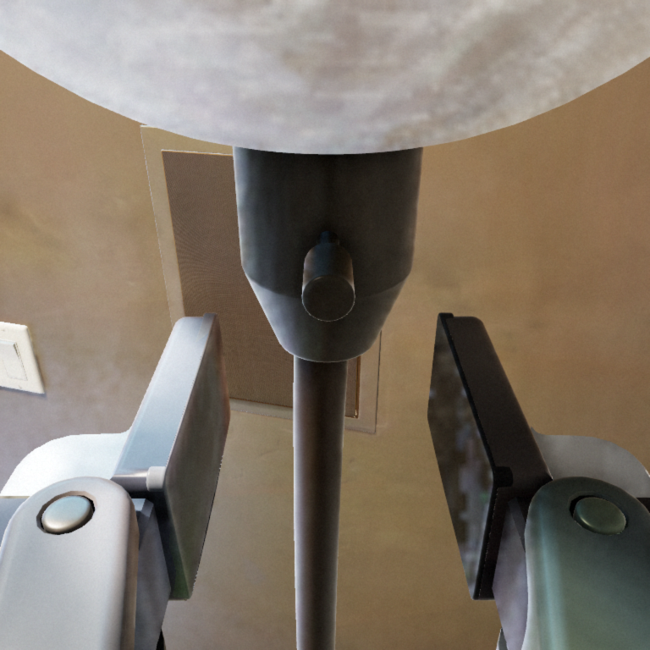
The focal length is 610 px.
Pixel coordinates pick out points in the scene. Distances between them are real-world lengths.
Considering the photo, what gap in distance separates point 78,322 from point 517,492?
2.626 feet

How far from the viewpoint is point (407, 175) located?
138 mm

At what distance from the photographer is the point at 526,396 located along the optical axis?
68.0 centimetres

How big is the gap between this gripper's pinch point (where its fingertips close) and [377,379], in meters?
0.621

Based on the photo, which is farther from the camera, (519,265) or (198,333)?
(519,265)

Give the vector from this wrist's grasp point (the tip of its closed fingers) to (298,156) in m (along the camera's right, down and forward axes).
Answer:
(-0.006, -0.042, 0.024)

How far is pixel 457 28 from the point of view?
0.070 meters

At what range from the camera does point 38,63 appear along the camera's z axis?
9.3 centimetres

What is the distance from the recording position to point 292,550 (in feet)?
3.024

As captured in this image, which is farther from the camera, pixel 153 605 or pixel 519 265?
pixel 519 265

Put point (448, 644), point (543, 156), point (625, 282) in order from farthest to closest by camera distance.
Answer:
1. point (448, 644)
2. point (625, 282)
3. point (543, 156)

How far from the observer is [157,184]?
2.150ft

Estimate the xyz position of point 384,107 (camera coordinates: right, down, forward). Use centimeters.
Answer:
(0.8, -3.0, 8.5)

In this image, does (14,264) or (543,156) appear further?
(14,264)

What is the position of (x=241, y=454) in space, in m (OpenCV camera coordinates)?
(-0.115, 0.178, 0.844)

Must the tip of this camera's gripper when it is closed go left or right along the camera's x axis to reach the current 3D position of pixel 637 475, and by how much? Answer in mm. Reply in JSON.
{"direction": "right", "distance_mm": 35}

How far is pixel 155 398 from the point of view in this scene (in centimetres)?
7.8

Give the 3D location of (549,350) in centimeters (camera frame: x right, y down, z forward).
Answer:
(23.6, 2.7, 64.3)

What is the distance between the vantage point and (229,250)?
67.5cm

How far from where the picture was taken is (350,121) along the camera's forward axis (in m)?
0.089

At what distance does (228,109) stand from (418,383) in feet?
2.105

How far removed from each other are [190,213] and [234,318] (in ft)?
0.439

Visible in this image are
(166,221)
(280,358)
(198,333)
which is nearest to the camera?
(198,333)

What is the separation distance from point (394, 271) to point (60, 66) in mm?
85

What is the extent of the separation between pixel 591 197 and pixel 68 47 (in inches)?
21.71

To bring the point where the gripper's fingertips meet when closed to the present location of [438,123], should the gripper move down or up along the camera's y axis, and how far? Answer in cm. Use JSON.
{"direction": "up", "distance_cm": 3.7}

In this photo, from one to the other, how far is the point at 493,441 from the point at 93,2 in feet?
0.222
